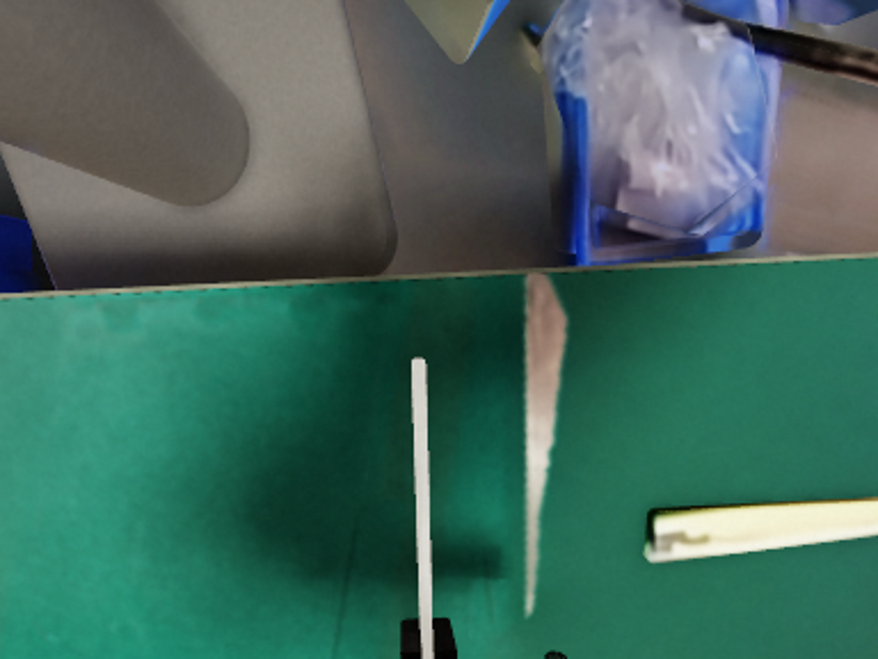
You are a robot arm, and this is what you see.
[request] How far apart sideways are the gripper tips and the cream bar at pixel <805, 520>, and in what direction? Use centimeters.
[reply] Right 17.8 cm.
[request] To point directly at the cream bar at pixel <805, 520>, which way does the arm need to shift in the wrist camera view, upward or downward?
[reply] Up.
[request] Would moving the gripper 8.1 cm in its pointing direction leave it still before the cream bar at pixel <805, 520>?
[reply] No.
